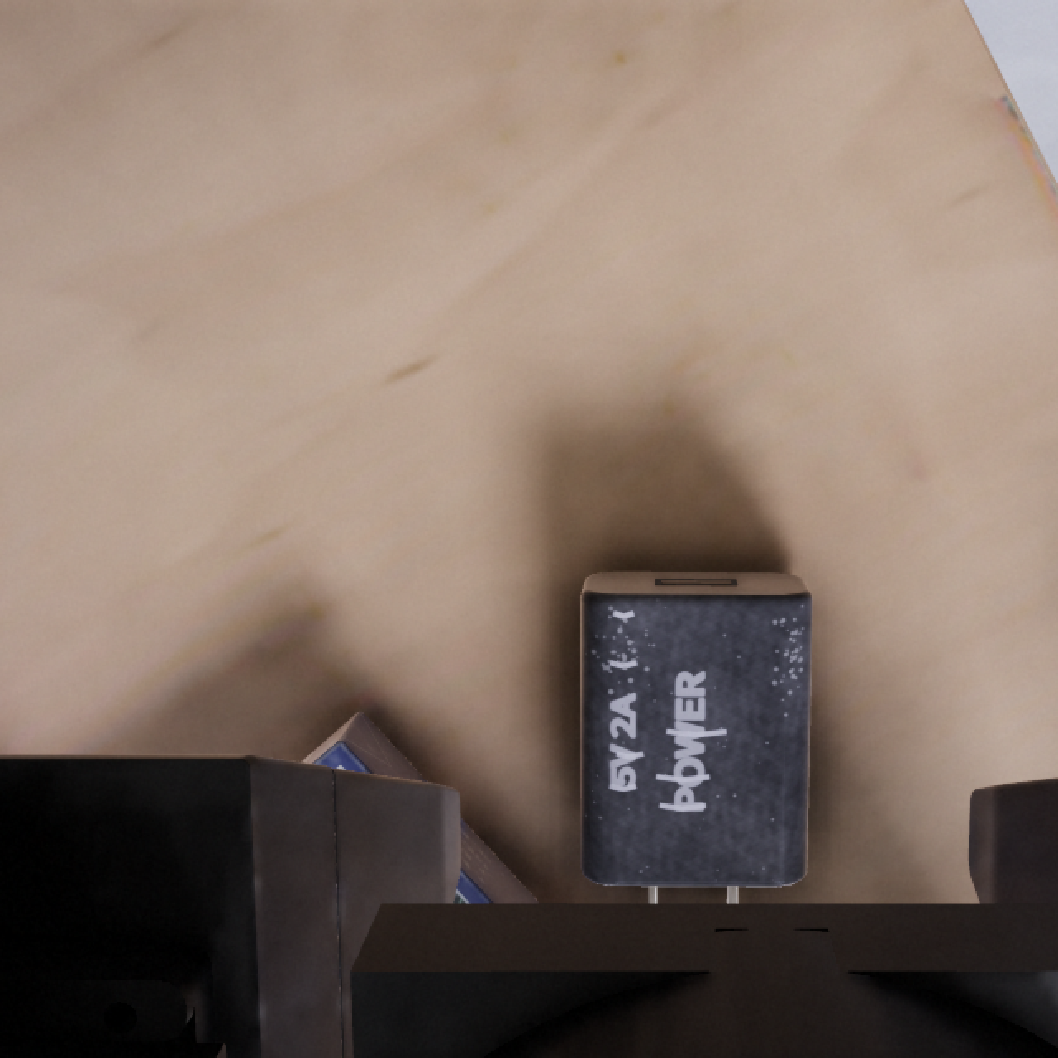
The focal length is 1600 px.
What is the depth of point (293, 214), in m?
0.25
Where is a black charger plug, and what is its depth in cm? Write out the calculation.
Pixel: (719, 728)
Opposite edges: (696, 572), (696, 886)
Apparent size = 886 − 572 = 314 px
True size ≈ 4.8 cm
Distance from the camera = focal length × true size ÷ apparent size = 1600 × 4.8 ÷ 314 = 24.5 cm
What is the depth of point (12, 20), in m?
0.25
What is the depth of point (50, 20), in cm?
24.7
